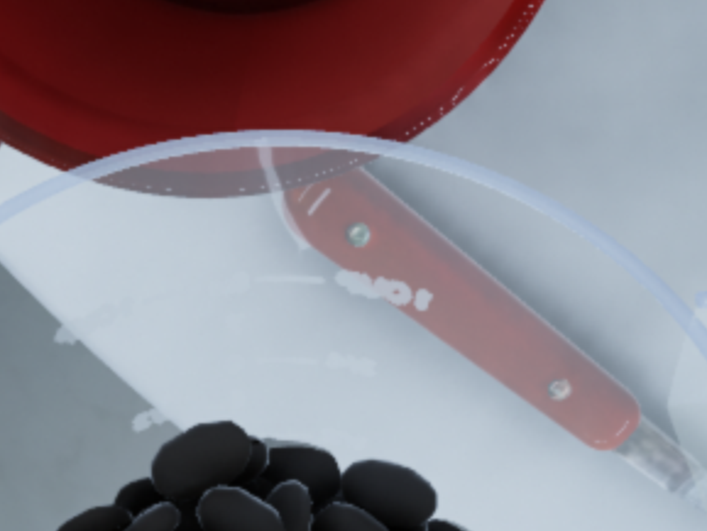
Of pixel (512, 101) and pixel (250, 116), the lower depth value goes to pixel (250, 116).
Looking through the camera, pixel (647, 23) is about 9 inches away.
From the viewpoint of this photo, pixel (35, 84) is 6 inches away.
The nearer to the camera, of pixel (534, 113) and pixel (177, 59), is pixel (177, 59).
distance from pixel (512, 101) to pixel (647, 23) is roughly 1 inch
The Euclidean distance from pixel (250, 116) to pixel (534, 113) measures 3 inches.
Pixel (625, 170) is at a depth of 9 inches.
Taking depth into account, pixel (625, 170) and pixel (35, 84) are 5 inches apart.
